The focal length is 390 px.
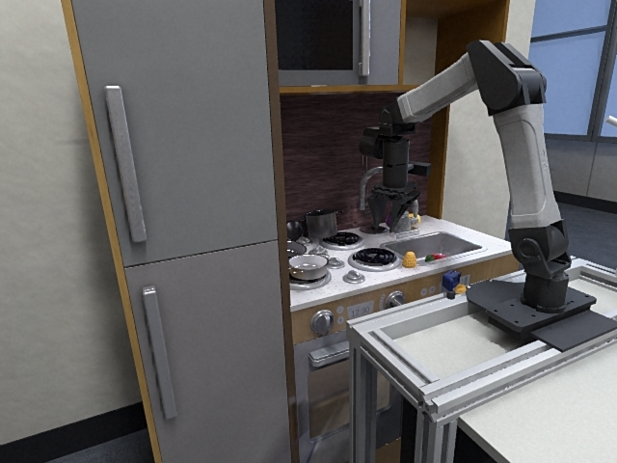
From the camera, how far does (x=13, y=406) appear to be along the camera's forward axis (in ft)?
3.454

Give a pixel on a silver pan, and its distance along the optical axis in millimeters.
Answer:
[304,267], 915 millimeters

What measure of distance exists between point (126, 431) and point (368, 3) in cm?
134.8

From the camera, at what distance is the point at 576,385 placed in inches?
22.38

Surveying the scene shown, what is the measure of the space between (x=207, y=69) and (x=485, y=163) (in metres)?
1.286

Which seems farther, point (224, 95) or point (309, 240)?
point (309, 240)

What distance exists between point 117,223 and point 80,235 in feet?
1.630

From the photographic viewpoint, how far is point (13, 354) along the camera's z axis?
1019mm

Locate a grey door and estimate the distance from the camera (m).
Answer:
(150, 117), 0.590 m

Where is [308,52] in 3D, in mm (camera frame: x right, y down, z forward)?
(1, -364, 794)

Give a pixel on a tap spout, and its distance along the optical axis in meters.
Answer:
[367,175], 1.135 meters

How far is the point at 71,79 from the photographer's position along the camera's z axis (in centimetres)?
91.4

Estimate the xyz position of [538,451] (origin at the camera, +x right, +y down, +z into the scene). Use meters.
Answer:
(0.274, 0.263, 0.465)

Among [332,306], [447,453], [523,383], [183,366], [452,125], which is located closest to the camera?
[447,453]

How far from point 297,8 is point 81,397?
1.172 meters

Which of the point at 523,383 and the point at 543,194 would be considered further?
the point at 543,194

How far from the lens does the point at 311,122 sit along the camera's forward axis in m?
1.097

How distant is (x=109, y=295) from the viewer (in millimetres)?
1082

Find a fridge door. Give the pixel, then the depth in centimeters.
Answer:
(234,301), 73.3 centimeters

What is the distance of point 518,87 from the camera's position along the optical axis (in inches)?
23.45

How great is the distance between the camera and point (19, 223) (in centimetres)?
94.7

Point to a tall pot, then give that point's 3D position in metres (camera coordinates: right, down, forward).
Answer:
(317,221), at (0.026, -0.028, 1.095)
